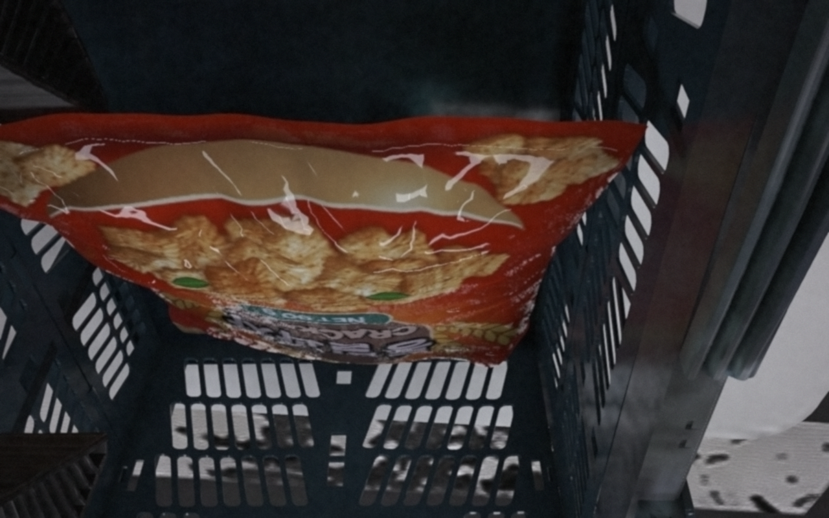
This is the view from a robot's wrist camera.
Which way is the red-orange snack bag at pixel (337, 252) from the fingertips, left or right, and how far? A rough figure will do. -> 6 cm right, roughly.
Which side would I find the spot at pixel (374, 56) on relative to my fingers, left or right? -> Right, I think.
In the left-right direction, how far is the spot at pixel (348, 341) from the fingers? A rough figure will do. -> 6 cm right, more or less.
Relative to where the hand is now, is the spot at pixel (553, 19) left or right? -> For the spot at pixel (553, 19), it's right.
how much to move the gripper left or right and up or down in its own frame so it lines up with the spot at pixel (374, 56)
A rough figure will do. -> Move the gripper 7 cm right and 8 cm up.
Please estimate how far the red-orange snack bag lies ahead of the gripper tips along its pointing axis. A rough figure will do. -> The red-orange snack bag: 1 cm.
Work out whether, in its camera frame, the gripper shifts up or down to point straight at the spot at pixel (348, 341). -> Move the hand down.
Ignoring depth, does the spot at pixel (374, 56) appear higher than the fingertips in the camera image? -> Yes.
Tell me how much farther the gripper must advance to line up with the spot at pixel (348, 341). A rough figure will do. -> About 7 cm along the axis.
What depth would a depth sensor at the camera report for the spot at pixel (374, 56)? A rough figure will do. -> It's about 27 cm away.
